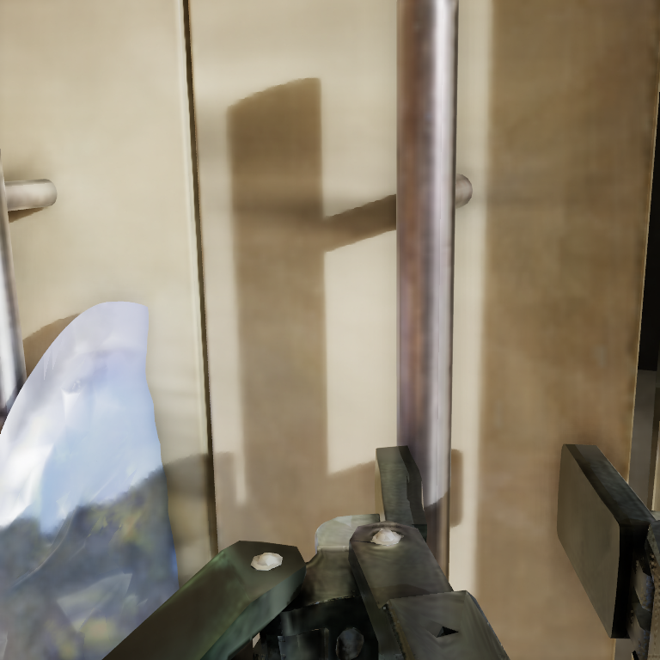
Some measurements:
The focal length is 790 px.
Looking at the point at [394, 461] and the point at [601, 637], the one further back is the point at [601, 637].
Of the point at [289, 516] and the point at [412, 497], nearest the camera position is the point at [412, 497].
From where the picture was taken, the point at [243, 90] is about 7.8 inches away.
